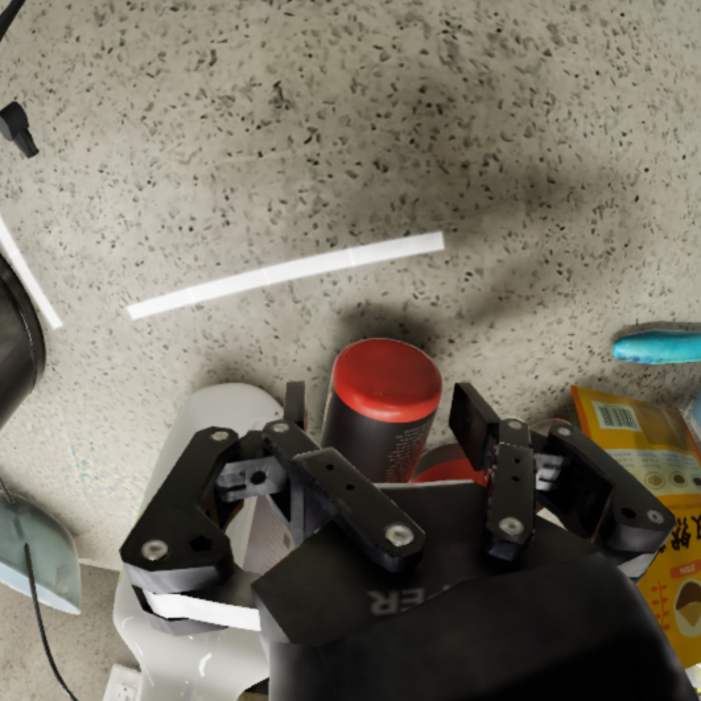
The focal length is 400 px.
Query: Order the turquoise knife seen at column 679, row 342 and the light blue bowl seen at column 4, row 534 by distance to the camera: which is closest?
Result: turquoise knife
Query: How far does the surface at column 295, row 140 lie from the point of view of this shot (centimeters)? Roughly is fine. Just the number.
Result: 14
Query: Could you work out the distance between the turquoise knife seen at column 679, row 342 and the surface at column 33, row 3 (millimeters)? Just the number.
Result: 360
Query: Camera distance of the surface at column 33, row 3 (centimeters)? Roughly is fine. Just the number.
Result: 8
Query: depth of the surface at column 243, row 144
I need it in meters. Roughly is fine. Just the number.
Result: 0.14
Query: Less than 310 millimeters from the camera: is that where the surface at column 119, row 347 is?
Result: Yep.
